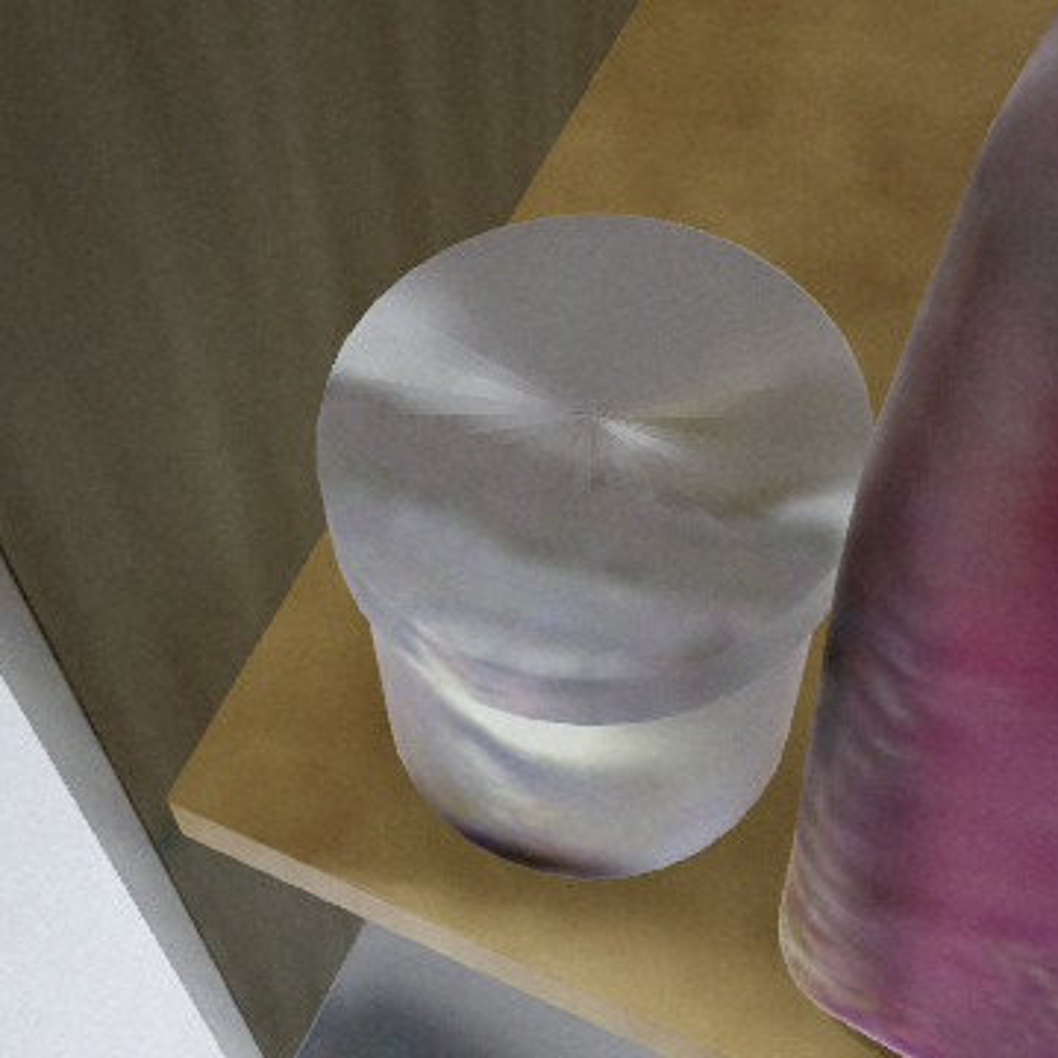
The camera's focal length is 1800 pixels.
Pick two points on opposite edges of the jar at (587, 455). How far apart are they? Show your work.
True span ≈ 9.8 cm
Edge pixels: (490, 851), (646, 217)
Span in the image = √((646 - 490)² + (851 - 217)²) = 653 px
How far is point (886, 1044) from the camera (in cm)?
25.5
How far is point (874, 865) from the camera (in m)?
0.212
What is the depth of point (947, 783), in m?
0.184
